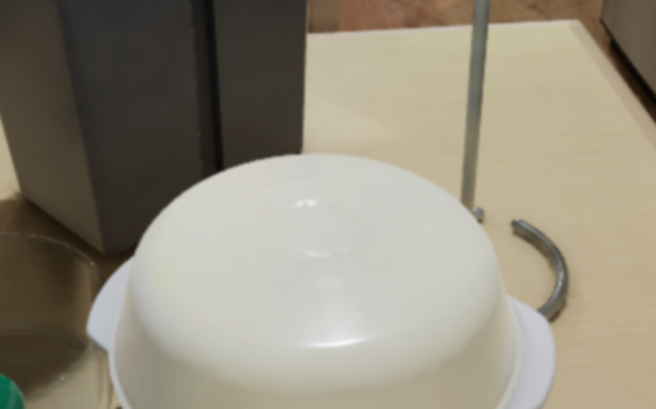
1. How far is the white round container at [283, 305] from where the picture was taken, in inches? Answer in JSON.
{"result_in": 16.5}
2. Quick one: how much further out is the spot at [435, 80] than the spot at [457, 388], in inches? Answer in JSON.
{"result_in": 17.7}
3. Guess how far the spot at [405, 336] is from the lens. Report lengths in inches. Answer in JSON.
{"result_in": 16.1}
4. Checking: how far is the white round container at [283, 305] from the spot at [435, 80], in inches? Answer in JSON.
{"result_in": 19.3}
